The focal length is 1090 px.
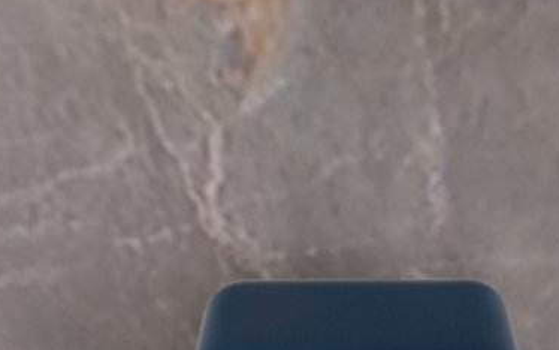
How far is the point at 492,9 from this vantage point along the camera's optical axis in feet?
0.470

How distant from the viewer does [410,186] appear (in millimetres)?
155

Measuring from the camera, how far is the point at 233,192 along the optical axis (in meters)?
0.159

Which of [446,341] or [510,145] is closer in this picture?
[446,341]

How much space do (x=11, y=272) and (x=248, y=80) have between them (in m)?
0.049

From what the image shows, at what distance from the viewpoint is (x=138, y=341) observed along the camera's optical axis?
172 mm

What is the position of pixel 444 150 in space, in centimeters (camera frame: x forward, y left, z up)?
(15.2, -2.3, 0.3)

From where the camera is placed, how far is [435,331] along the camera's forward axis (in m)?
0.116

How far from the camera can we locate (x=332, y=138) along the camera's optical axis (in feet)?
0.504

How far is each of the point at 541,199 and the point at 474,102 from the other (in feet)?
0.059

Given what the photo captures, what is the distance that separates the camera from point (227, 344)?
0.116 meters

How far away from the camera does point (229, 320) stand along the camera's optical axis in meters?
0.120

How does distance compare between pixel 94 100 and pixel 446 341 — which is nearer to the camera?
pixel 446 341

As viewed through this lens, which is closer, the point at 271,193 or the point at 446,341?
the point at 446,341

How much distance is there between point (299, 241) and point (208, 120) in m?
0.023

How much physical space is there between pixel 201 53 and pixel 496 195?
4.6cm

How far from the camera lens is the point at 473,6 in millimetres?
143

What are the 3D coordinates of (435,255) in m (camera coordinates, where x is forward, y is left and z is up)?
(0.160, -0.023, -0.012)

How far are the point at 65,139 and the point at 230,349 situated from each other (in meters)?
0.056

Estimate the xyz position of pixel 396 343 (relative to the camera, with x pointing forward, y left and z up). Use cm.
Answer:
(11.4, -1.2, -1.8)

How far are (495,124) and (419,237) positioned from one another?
0.021m
